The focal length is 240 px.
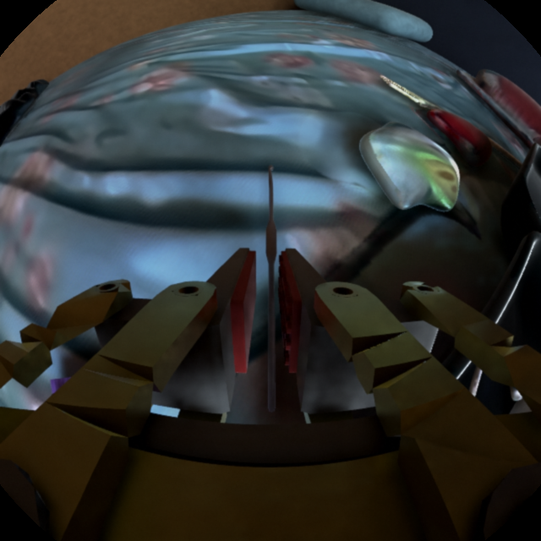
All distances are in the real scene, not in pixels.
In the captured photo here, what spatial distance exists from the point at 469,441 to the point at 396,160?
15.4 cm

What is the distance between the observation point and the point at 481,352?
0.023m

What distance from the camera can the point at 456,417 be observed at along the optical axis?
14mm

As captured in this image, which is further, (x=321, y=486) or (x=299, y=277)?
(x=299, y=277)

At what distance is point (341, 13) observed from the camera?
1.510 ft

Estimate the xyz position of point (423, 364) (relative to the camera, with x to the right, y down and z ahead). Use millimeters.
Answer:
(17, 11, 21)

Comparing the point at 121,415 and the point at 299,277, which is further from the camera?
the point at 299,277

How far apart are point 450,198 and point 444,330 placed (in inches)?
5.48

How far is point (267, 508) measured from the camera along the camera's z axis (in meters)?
0.012

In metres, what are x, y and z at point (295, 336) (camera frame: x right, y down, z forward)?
(0.006, 0.016, 0.055)

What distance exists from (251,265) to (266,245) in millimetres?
40

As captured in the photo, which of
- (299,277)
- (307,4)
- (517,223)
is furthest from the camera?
(307,4)

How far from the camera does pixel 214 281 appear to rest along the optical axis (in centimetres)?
6.3

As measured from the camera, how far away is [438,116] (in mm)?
174

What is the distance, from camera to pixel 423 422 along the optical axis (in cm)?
1.5

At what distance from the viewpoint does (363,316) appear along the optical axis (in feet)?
0.110

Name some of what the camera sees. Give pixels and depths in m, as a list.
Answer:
- thin rod (270, 249): 0.119 m
- dark red rounded block (470, 144): 0.153 m
- cream back scratcher (418, 101): 0.193 m
- small translucent packet (421, 165): 0.121 m

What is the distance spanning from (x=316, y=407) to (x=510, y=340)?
0.135 feet
